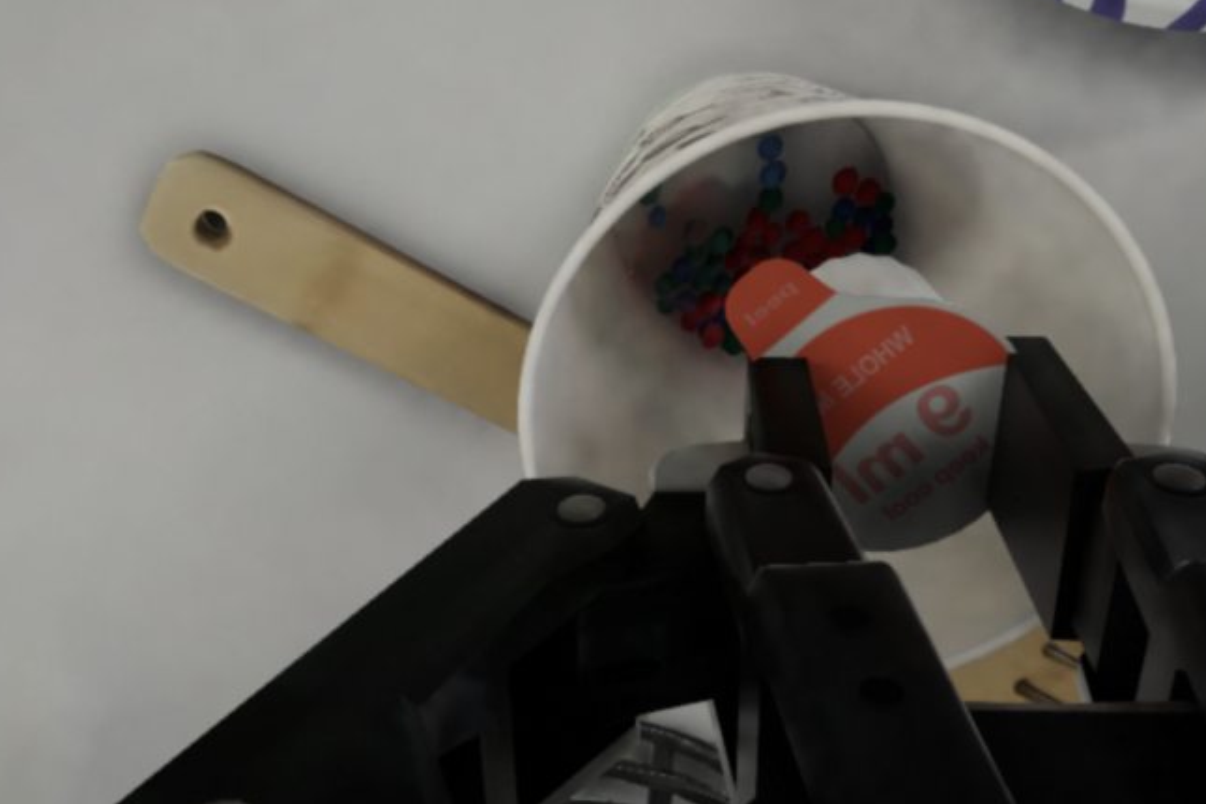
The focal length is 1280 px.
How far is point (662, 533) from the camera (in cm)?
12.6
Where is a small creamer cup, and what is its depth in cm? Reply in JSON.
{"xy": [885, 358], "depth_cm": 15.7}
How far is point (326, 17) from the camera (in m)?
0.26
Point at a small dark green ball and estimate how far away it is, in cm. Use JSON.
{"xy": [881, 208], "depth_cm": 26.5}
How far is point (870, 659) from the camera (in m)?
0.09
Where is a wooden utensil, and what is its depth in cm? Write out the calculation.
Position in the image: (387, 320)
Opposite edges: (322, 340), (373, 236)
Apparent span = √((373 − 322)² + (340 − 236)²) = 116 px
Physical span ≈ 2.6 cm
Depth = focal length × physical span ÷ apparent span = 1280 × 2.6 ÷ 116 = 28.7 cm
